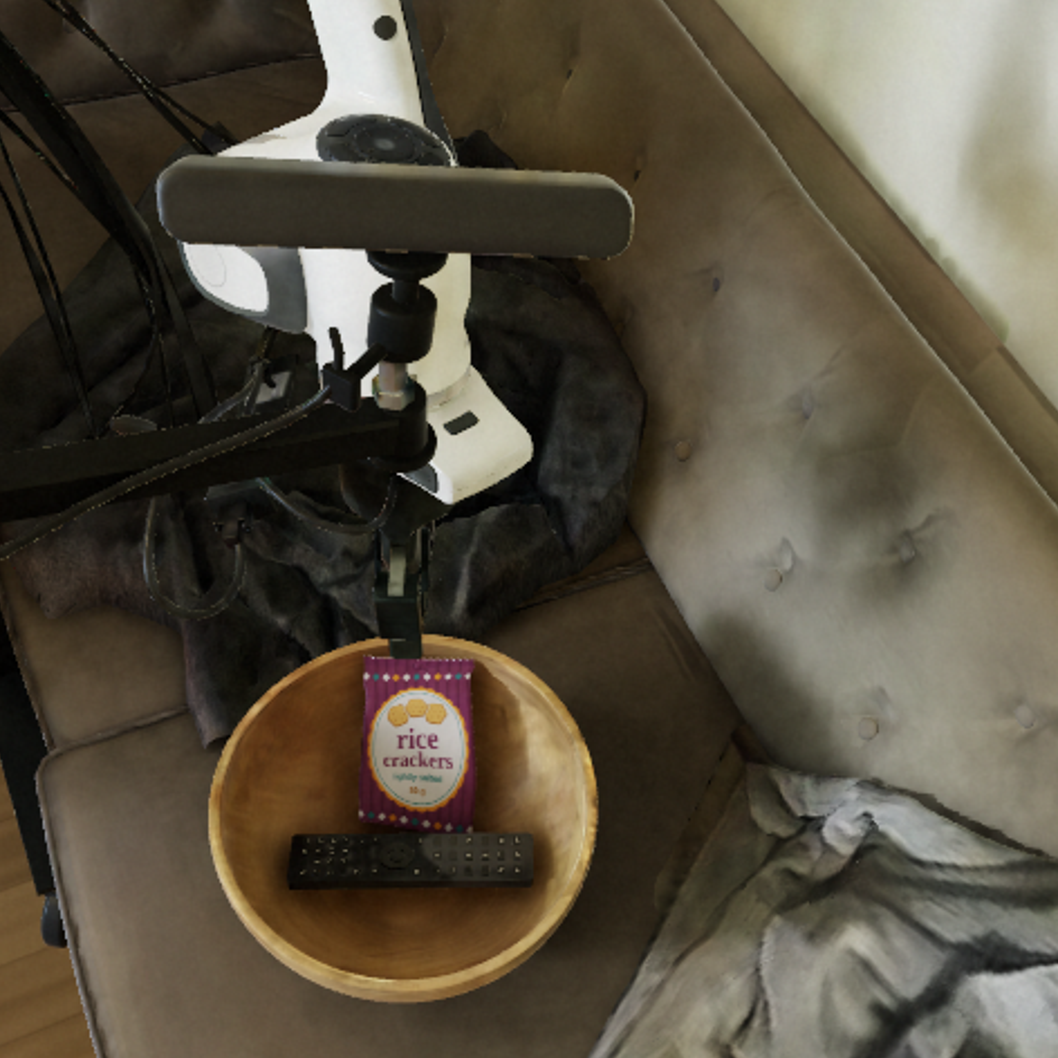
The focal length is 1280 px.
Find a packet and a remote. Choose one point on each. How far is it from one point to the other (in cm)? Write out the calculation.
Packet: at (404, 785), depth ≈ 100.5 cm
Remote: at (435, 850), depth ≈ 98.1 cm
Difference across the image ≈ 5.3 cm
Depth difference = 100.5 - 98.1 = 2.4 cm
Distance = √(difference across the image² + depth difference²) = √(5.3² + 2.4²) = 5.8 cm
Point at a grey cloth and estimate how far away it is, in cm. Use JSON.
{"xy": [832, 1005], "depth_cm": 91.9}
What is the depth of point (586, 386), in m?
1.196
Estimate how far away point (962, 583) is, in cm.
96.5
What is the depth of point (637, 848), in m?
1.068
